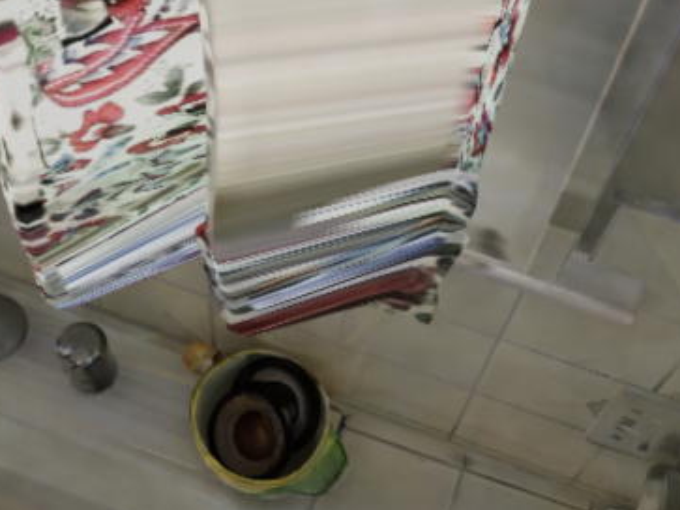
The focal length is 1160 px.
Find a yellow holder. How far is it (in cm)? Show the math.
Pixel: (306, 469)
Opposite edges: (257, 348), (276, 498)
Size in the image = sqrt((276 - 257)**2 + (498 - 348)**2) = 151 px
Physical size ~ 12.3 cm
Depth = focal length * physical size / size in the image = 1160 * 12.3 / 151 = 94.5 cm
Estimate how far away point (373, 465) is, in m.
1.00
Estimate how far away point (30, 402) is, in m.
1.01
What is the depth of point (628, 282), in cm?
66.6
